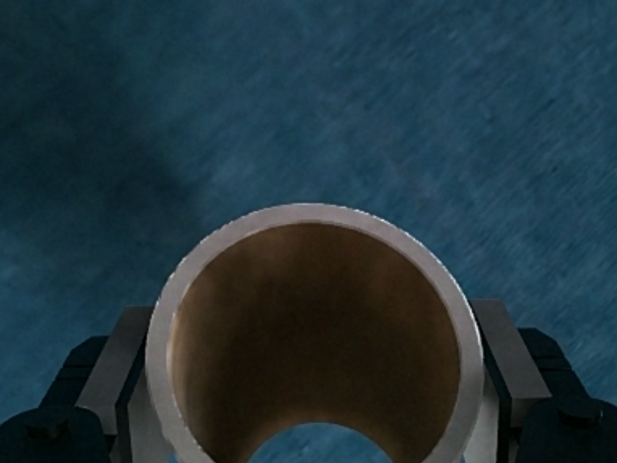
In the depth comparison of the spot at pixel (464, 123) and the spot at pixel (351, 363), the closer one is the spot at pixel (351, 363).
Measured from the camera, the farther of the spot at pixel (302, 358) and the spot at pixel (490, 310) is the spot at pixel (302, 358).
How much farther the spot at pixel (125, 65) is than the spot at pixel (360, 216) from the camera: 0.092 m.
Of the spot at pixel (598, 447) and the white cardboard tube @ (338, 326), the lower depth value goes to the spot at pixel (598, 447).
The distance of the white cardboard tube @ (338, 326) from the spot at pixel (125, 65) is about 0.094 m.
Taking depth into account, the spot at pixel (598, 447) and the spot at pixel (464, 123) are 0.182 m apart.
